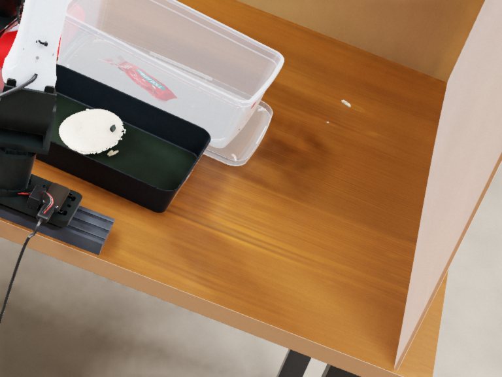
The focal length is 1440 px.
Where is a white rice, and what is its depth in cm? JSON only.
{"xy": [85, 125], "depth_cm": 203.6}
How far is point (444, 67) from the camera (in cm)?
250.6
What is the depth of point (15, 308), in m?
2.86
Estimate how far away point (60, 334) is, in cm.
284.4
